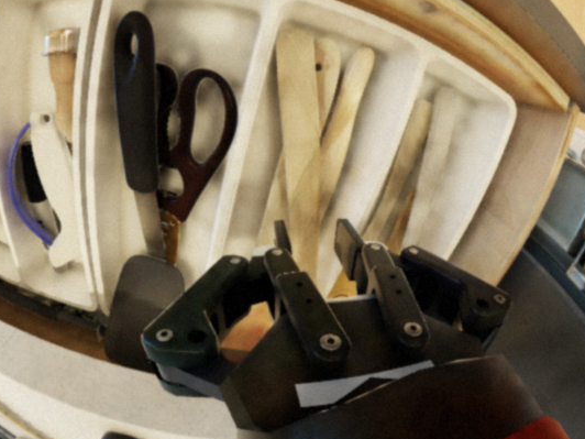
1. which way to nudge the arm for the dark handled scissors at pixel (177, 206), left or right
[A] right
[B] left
[B]
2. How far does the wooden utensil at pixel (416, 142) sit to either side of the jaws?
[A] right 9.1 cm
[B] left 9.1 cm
[A]
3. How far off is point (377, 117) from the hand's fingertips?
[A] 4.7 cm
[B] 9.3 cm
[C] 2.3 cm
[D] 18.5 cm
[B]
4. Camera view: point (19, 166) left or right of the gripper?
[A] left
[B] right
[A]
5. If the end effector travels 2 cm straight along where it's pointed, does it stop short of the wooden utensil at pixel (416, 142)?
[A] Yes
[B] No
[A]
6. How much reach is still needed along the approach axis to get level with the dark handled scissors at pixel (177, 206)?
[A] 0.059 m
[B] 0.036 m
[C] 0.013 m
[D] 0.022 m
[B]
